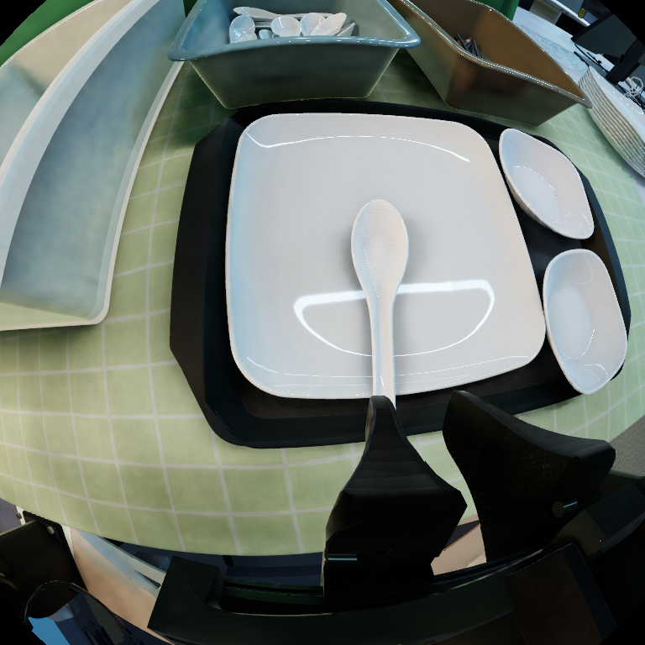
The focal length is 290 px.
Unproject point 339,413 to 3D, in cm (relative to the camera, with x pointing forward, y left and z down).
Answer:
(19.2, -1.2, 6.2)

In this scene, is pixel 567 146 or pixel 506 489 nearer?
pixel 506 489

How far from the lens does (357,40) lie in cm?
15.8

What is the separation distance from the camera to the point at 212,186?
7.48 inches

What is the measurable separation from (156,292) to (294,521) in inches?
8.06

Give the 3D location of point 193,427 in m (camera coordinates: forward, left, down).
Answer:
(0.189, 0.094, 0.076)

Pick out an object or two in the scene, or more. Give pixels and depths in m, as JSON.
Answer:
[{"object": "white spoon", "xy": [377, 247], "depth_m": 0.199}, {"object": "white dish", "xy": [558, 198], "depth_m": 0.233}]

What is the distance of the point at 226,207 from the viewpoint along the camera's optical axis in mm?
200

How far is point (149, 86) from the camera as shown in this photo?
206 mm

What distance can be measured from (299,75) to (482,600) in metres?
0.333

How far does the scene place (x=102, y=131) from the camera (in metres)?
0.155

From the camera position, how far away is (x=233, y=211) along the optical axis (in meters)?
0.195

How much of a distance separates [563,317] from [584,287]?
4.8 centimetres

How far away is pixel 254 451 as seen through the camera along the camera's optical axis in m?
0.188

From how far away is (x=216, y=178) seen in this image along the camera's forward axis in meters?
0.193

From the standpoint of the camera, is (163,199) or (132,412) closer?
(132,412)

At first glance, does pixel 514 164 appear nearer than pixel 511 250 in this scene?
No

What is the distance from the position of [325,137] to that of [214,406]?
0.767ft
